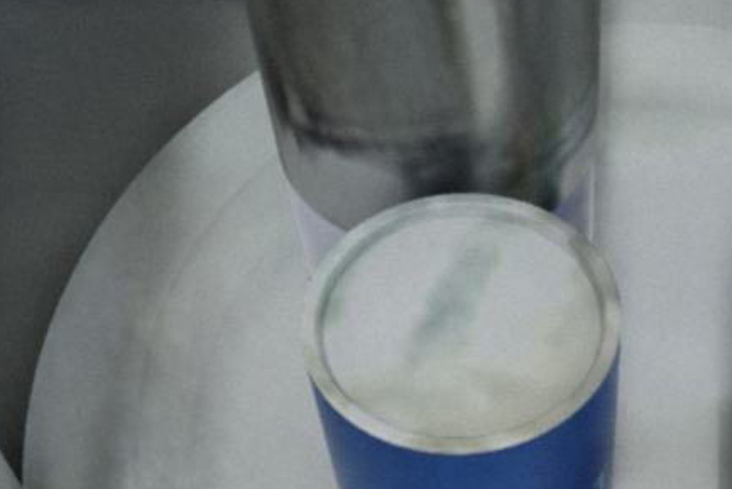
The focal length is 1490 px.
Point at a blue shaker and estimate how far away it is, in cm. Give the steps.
Pixel: (411, 352)
Opposite edges: (330, 457), (614, 457)
Span in the image = 614 - 330 = 284 px
Real span ≈ 3.9 cm
Depth = focal length · real span / span in the image = 1490 · 3.9 / 284 = 20.5 cm
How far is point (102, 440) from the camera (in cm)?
26.9
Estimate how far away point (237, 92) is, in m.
0.313
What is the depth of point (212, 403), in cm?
29.1
